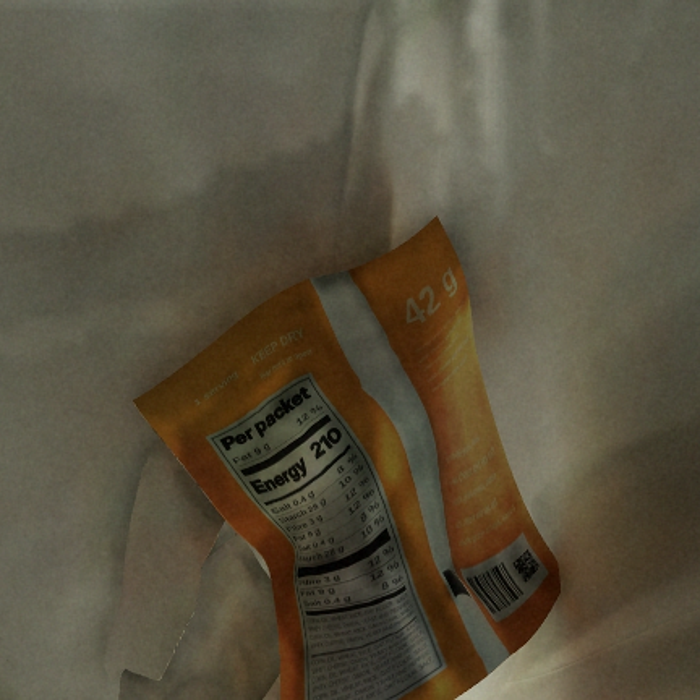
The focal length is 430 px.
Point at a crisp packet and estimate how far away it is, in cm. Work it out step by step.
Pixel: (357, 451)
Edge pixels: (277, 293), (473, 686)
Span in pixels = √((473 - 277)² + (686 - 293)²) = 439 px
Physical span ≈ 15.4 cm
Depth = focal length · physical span / span in pixels = 430 · 15.4 / 439 = 15.1 cm
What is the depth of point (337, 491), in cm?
16.6
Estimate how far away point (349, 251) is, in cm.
19.4
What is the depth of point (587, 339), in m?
0.169
